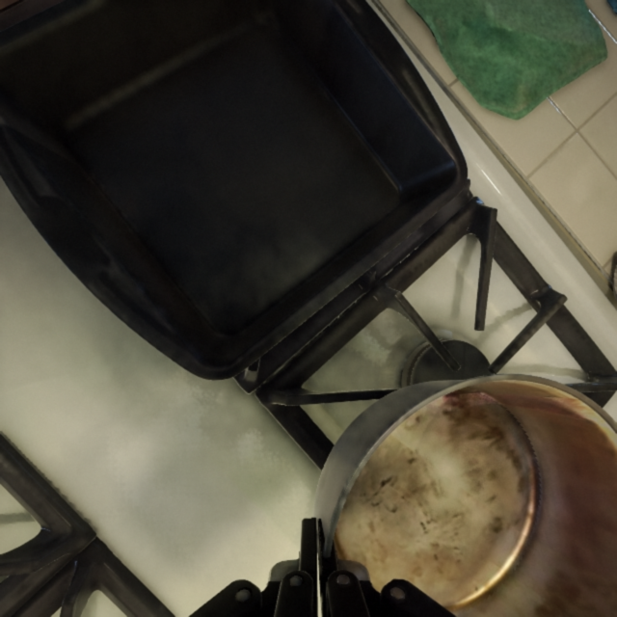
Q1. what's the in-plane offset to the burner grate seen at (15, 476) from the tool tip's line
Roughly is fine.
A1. Correction is 8 inches left and 0 inches up.

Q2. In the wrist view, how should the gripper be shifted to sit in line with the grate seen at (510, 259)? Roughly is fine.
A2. That's 7 inches right and 7 inches up.

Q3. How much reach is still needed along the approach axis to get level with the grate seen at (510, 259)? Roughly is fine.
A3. It's 5 inches.

